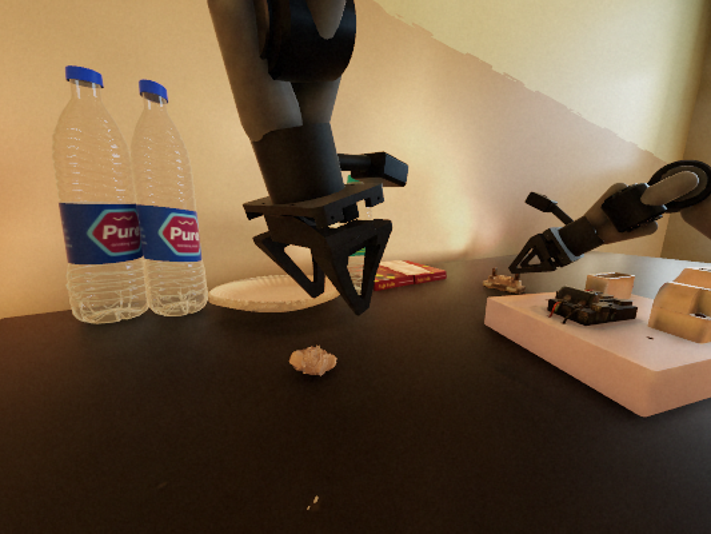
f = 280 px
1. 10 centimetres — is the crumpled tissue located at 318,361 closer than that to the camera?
No
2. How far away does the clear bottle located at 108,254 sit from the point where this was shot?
Roughly 37 centimetres from the viewpoint.
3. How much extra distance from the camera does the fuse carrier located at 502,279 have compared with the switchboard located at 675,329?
The gap is 31 centimetres.
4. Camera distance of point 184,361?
Estimated at 29 centimetres.
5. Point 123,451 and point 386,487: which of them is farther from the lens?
Point 123,451 is further.
